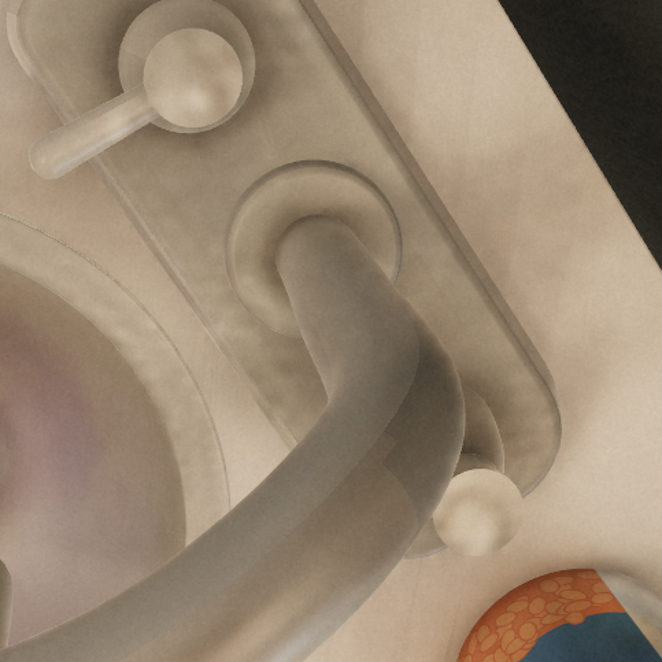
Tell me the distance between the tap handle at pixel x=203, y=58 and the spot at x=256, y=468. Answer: 11.8 cm.
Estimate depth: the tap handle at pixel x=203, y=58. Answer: 23.4 cm.
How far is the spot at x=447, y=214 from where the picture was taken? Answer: 30.8 cm.
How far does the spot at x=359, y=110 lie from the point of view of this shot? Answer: 28.8 cm.
